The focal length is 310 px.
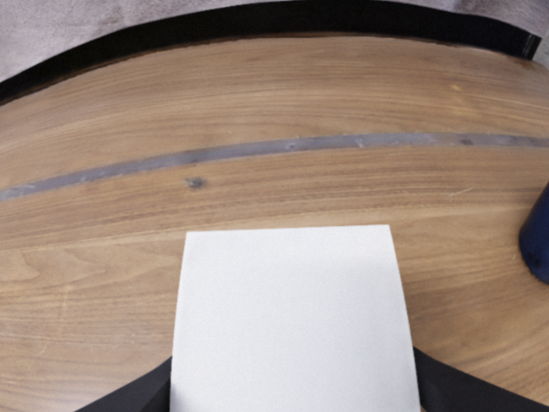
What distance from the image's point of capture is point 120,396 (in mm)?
57

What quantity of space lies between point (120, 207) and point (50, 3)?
1.102ft

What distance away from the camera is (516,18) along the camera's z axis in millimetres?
316

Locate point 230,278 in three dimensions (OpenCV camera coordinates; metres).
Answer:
(-0.013, 0.020, 0.085)

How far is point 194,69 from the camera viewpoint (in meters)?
0.366

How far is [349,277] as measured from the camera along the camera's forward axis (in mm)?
83

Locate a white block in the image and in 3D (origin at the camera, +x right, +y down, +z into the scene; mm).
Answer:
(283,348), at (2, 36, 73)

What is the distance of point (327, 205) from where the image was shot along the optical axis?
229mm

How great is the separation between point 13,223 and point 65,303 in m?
0.132

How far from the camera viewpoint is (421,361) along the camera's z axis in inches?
2.74

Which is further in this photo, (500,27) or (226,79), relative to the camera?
(500,27)

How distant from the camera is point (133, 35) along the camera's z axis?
411mm

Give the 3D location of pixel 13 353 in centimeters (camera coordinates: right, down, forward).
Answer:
(-20.7, 10.9, 16.3)

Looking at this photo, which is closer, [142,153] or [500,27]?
[142,153]

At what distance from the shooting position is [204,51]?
0.397 meters

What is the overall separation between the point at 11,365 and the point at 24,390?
1.01 inches

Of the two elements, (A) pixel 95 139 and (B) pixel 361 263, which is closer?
(B) pixel 361 263

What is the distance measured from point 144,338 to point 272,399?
0.468 ft
